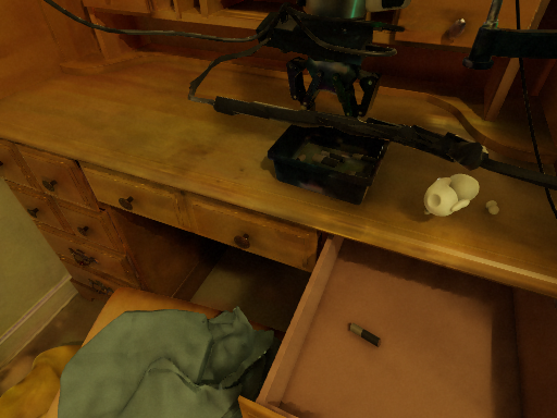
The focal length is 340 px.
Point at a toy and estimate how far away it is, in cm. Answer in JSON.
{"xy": [456, 189], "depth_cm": 45.9}
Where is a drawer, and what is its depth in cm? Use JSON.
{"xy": [74, 248], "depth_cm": 101.8}
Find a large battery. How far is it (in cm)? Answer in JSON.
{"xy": [372, 339], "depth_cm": 53.0}
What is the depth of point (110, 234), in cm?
87.4
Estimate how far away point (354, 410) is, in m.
0.469
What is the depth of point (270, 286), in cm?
135.1
